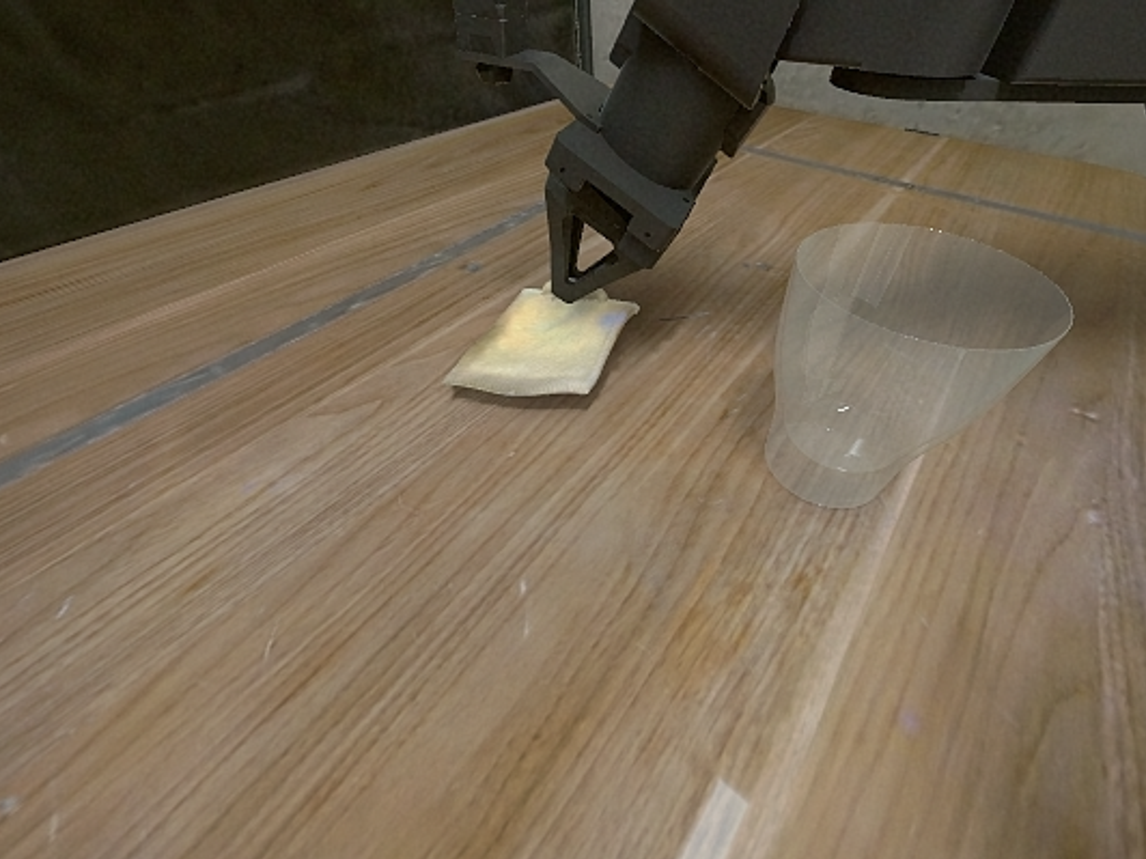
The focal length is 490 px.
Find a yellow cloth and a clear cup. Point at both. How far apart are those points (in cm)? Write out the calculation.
Yellow cloth: at (541, 336), depth ≈ 29.4 cm
Clear cup: at (864, 388), depth ≈ 17.0 cm
Difference across the image ≈ 13.1 cm
Depth difference = 29.4 − 17.0 = 12.4 cm
Straight-line distance = √(difference across the image² + depth difference²) = √(13.1² + 12.4²) = 18.0 cm
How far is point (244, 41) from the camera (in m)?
0.446
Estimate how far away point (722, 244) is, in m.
0.426
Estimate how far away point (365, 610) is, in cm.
19.7
